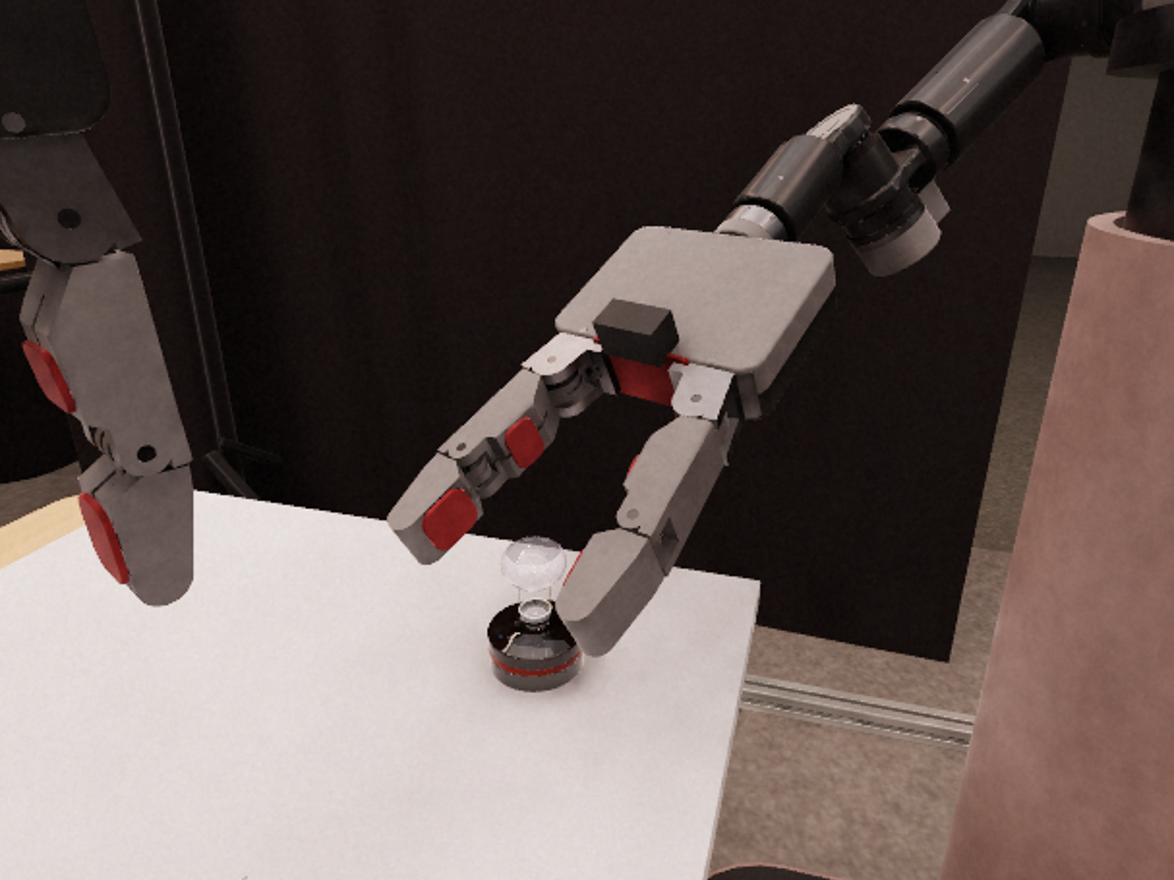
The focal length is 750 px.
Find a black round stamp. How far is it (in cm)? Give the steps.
Location: (534, 571)
Edges: (517, 540), (539, 676)
Size in the image = √((539 - 517)² + (676 - 540)²) = 138 px
Actual size ≈ 7.1 cm
Depth = focal length × actual size / size in the image = 750 × 7.1 / 138 = 38.6 cm
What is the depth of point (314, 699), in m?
0.389
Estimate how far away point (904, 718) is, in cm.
112.8
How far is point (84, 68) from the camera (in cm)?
21.2
